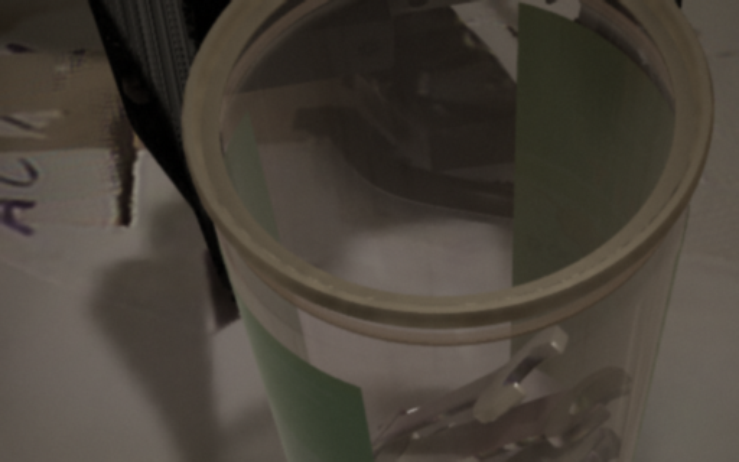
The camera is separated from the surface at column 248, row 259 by nineteen centimetres.
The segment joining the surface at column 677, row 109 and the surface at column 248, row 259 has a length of seven centimetres.
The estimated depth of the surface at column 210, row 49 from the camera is twenty-one centimetres.
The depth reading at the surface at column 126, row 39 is twenty-seven centimetres.
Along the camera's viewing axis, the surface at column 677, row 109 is twenty centimetres out.
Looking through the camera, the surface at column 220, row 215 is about nineteen centimetres away.
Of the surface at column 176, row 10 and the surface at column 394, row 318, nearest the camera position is the surface at column 394, row 318.
